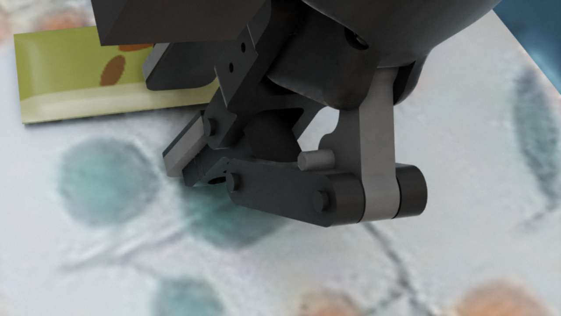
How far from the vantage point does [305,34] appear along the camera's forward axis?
11.36 inches

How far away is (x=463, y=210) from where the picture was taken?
389 mm

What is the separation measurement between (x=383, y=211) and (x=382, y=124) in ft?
0.064

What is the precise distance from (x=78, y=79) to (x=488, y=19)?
0.455 ft

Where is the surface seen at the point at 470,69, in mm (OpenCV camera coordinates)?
(63, -29, 416)

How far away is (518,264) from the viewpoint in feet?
1.250

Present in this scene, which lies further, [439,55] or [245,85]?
[439,55]

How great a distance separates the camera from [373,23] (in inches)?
10.18

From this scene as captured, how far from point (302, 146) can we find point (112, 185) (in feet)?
0.199

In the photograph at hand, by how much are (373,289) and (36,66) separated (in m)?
0.126

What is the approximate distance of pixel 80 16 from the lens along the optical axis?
0.417m

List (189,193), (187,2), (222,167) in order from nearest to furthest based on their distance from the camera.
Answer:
1. (187,2)
2. (222,167)
3. (189,193)

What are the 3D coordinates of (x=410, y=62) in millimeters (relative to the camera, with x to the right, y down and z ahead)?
(29, -21, 278)

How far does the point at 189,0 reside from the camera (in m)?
0.205

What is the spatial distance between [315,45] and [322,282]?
10.8 centimetres

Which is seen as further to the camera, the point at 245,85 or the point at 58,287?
the point at 58,287

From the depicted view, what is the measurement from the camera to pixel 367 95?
28.4 centimetres

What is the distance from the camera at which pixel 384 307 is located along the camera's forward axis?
370mm

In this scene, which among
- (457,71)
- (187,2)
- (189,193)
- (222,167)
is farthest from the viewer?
(457,71)

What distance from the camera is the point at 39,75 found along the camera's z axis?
0.395m

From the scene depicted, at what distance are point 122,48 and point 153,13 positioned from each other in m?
0.198

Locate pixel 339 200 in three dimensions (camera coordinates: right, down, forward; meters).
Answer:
(0.013, 0.009, 0.281)
